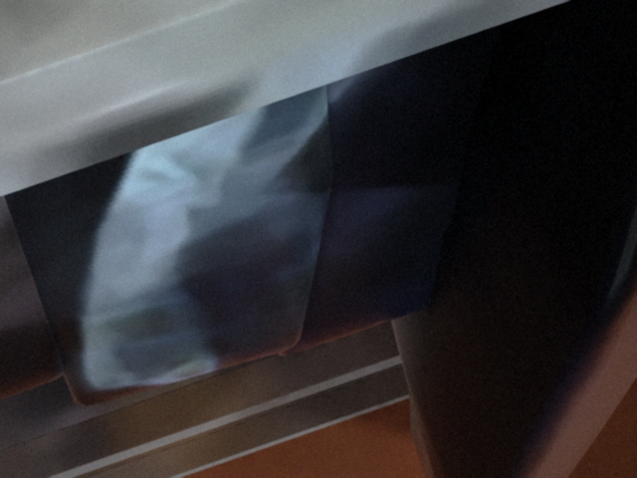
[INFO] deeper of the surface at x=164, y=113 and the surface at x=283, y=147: surface at x=283, y=147
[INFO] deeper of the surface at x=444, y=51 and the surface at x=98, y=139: surface at x=444, y=51
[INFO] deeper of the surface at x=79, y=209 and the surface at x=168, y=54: surface at x=79, y=209
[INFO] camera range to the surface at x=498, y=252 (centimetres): 35.8
